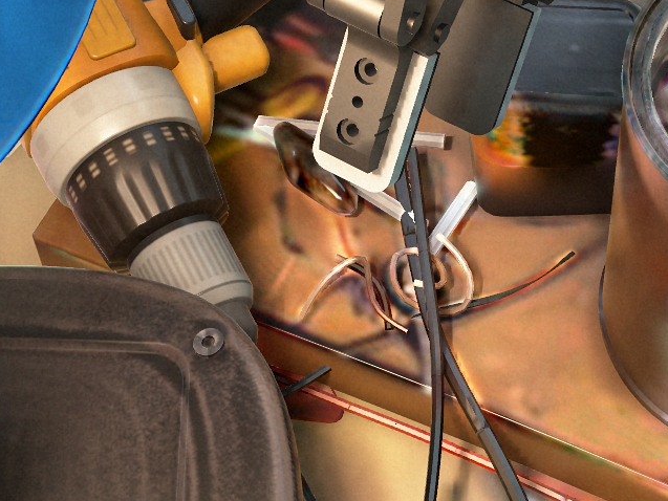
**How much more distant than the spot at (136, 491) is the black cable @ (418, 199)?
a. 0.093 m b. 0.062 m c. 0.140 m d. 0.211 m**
a. 0.093 m

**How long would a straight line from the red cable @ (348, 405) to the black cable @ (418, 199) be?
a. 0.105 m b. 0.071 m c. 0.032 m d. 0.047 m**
b. 0.071 m

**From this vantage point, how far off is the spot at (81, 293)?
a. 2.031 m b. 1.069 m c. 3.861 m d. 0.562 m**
d. 0.562 m

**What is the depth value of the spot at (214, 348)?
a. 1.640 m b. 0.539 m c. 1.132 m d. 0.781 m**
b. 0.539 m

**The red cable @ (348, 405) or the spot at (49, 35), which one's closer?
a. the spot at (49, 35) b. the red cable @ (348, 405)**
a. the spot at (49, 35)

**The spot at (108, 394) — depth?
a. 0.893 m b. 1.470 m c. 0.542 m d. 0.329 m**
c. 0.542 m

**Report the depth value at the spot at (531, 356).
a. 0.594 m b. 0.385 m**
a. 0.594 m

